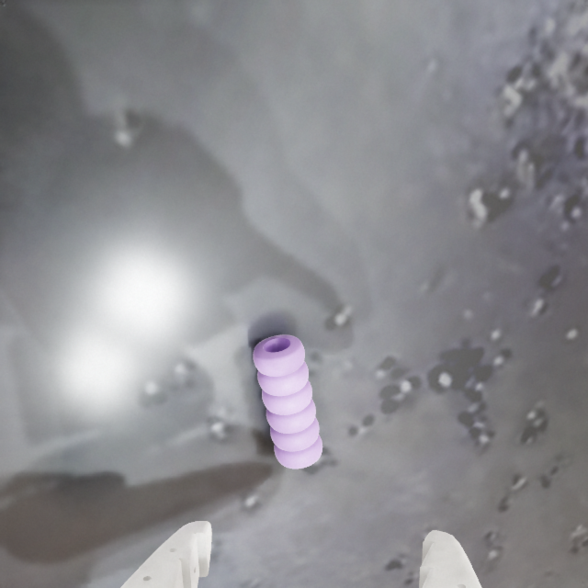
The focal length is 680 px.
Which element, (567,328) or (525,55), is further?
(567,328)

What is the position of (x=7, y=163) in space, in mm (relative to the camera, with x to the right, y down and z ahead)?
(-65, -30, 155)

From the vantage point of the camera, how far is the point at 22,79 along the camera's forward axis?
0.150 m

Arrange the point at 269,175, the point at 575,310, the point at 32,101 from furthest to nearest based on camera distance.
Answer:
1. the point at 575,310
2. the point at 269,175
3. the point at 32,101

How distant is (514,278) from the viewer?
20.9cm

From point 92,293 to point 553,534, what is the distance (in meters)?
0.195

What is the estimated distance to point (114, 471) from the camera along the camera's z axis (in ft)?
0.633

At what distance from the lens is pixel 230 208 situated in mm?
175

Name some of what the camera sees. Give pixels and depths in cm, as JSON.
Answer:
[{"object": "purple pen grip", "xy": [288, 419], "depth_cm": 18.6}]

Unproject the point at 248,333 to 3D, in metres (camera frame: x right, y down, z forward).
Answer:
(-0.013, 0.011, 0.189)

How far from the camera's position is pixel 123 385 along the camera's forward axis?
0.184m

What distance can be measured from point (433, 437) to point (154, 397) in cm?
9.3

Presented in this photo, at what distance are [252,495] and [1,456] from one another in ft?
0.242

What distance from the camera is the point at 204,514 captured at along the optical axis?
20.8cm

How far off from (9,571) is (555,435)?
18.1 centimetres

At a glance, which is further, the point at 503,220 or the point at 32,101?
the point at 503,220

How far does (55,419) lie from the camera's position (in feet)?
0.597

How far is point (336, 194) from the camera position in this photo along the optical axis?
182 millimetres
